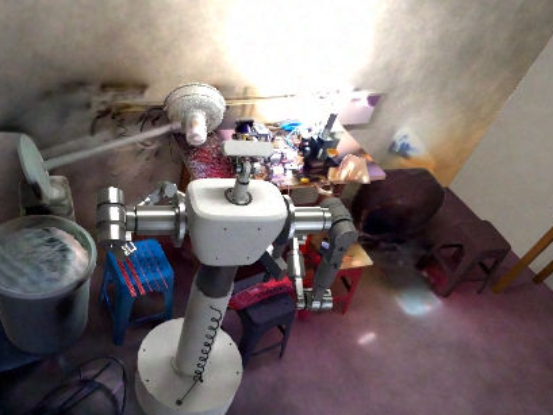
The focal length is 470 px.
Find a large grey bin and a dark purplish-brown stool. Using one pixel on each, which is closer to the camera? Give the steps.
Large grey bin: pixel (49, 288), depth ≈ 211.1 cm
Dark purplish-brown stool: pixel (484, 230), depth ≈ 311.3 cm
Depths: 211.1 < 311.3
Closer to the camera: large grey bin
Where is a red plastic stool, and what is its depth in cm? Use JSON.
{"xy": [342, 273], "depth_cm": 266.4}
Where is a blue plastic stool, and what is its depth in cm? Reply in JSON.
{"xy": [119, 319], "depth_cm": 239.2}
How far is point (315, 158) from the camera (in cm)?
254.7
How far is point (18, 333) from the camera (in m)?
2.27
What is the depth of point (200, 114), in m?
2.44
